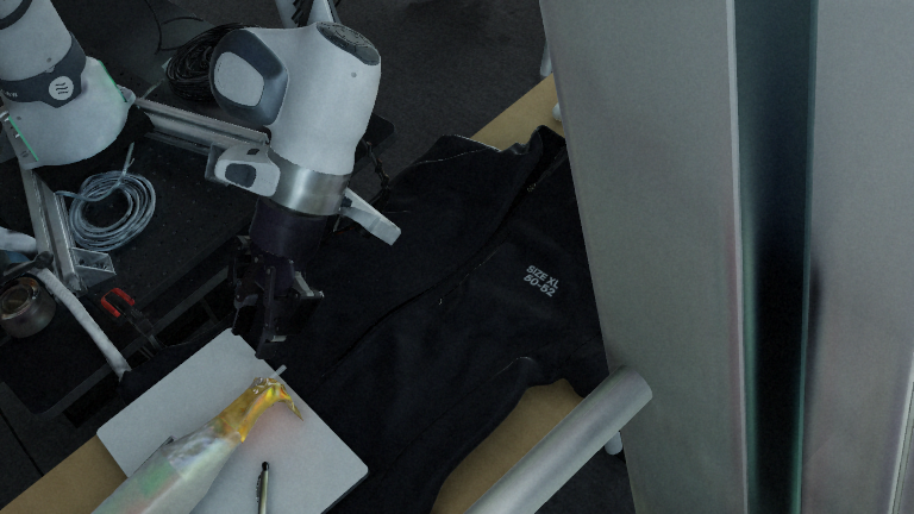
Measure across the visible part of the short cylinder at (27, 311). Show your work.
Actual size ≈ 7.8 cm
Endpoints: (27, 277), (27, 336)
Apparent size = 336 - 277 = 59 px
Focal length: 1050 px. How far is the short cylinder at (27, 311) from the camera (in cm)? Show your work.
Distance = focal length · actual size / apparent size = 1050 · 7.8 / 59 = 138.8 cm
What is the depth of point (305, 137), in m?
1.03
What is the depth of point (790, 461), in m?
0.83
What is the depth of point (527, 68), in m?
2.71
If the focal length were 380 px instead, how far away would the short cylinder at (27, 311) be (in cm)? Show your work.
Distance = focal length · actual size / apparent size = 380 · 7.8 / 59 = 50.2 cm
